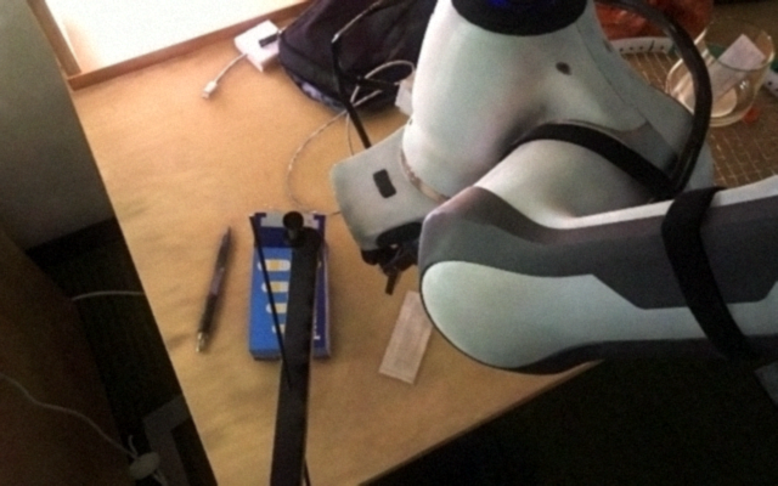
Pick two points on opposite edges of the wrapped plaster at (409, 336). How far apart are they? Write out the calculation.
True span ≈ 3.4 cm
Edge pixels: (394, 331), (426, 342)
Apparent span = sqrt((426 - 394)^2 + (342 - 331)^2) = 34 px
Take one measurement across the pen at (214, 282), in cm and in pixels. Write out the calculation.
True span ≈ 13.7 cm
Edge pixels: (198, 352), (227, 227)
Apparent span = sqrt((227 - 198)^2 + (352 - 227)^2) = 128 px
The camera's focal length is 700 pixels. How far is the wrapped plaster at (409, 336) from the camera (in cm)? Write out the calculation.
Distance from the camera = focal length * true span / apparent span = 700 * 3.4 / 34 = 70.0 cm
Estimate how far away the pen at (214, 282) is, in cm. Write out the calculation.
Distance from the camera = focal length * true span / apparent span = 700 * 13.7 / 128 = 74.9 cm
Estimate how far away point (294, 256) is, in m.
0.548
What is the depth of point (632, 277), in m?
0.262
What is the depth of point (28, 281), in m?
1.228
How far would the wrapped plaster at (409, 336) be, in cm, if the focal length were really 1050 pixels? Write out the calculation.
Distance from the camera = focal length * true span / apparent span = 1050 * 3.4 / 34 = 105.0 cm
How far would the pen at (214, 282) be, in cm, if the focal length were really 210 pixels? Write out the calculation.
Distance from the camera = focal length * true span / apparent span = 210 * 13.7 / 128 = 22.5 cm
